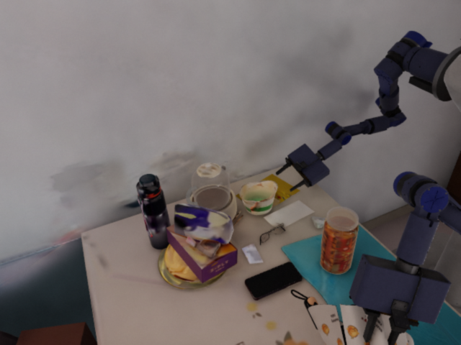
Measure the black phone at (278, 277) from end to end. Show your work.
True size: about 17.1 cm
Edges: (248, 291), (297, 270)
Size in pixels = sqrt((297 - 248)^2 + (291 - 270)^2) = 53 px
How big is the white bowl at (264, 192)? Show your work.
True size: about 13.4 cm
Edges: (240, 197), (274, 197)
Size in pixels = 274 - 240 = 34 px
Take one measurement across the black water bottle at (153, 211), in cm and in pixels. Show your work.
True size: about 7.9 cm
Edges: (142, 214), (167, 208)
Size in pixels = sqrt((167 - 142)^2 + (214 - 208)^2) = 26 px
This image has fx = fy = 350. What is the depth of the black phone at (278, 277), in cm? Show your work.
Depth = focal length * true size / size in pixels = 350 * 17.1 / 53 = 112.9 cm
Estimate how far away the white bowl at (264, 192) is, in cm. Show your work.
Depth = focal length * true size / size in pixels = 350 * 13.4 / 34 = 137.9 cm
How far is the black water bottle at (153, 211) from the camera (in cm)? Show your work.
Depth = focal length * true size / size in pixels = 350 * 7.9 / 26 = 106.3 cm
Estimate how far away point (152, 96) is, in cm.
119.0
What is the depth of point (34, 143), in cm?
110.9
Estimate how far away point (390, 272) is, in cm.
61.5
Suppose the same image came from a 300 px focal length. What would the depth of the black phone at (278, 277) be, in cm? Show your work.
Depth = focal length * true size / size in pixels = 300 * 17.1 / 53 = 96.8 cm
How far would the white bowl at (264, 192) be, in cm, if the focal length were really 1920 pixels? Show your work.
Depth = focal length * true size / size in pixels = 1920 * 13.4 / 34 = 756.7 cm
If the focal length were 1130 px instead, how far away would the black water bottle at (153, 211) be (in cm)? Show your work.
Depth = focal length * true size / size in pixels = 1130 * 7.9 / 26 = 343.3 cm
